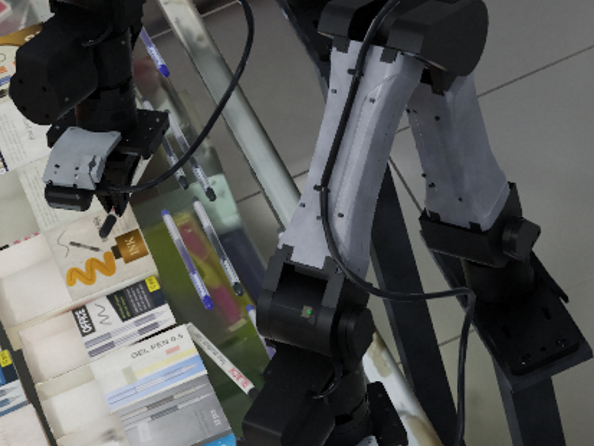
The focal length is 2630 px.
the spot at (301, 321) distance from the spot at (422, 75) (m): 0.24
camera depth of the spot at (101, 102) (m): 2.41
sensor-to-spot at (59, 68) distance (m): 2.33
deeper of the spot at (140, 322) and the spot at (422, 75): spot at (140, 322)
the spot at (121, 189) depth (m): 2.39
